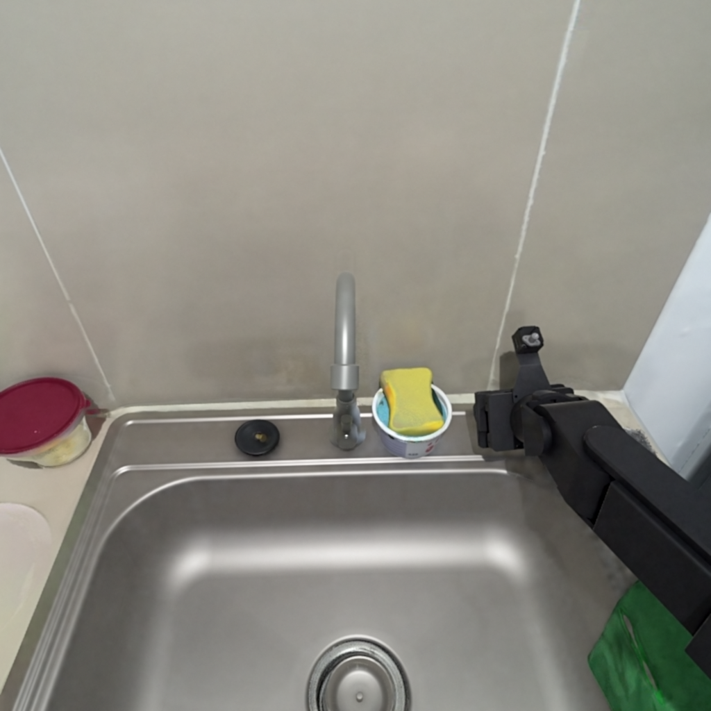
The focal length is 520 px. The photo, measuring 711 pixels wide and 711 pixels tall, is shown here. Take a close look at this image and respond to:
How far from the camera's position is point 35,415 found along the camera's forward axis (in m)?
0.62

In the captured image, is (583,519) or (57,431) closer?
(583,519)

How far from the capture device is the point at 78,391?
644 mm

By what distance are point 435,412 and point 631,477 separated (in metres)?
0.25

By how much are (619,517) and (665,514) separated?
4.1cm

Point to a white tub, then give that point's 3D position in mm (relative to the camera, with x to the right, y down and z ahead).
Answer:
(419, 445), at (77, 109, 628)

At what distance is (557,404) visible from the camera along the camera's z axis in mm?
504

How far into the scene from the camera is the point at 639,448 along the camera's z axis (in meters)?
0.43

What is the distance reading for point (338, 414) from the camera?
648 millimetres

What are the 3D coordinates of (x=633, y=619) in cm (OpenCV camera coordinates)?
(27.7, 26.3, 51.4)

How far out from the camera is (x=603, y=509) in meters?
0.43

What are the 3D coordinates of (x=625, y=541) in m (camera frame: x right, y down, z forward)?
(0.216, 0.149, 0.412)

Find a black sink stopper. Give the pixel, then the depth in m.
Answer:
(268, 438), 0.669 m

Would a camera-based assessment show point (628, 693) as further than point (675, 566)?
Yes

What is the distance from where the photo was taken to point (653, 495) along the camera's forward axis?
15.40 inches

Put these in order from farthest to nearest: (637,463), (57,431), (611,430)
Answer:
(57,431)
(611,430)
(637,463)

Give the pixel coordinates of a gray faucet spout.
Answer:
(348, 375)

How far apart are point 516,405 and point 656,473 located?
18.5cm

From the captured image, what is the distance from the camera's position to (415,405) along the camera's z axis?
627 millimetres

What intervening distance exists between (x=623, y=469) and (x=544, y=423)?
0.291 ft

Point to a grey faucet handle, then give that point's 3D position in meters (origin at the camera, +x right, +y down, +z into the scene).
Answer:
(344,435), at (-0.014, 0.098, 0.631)
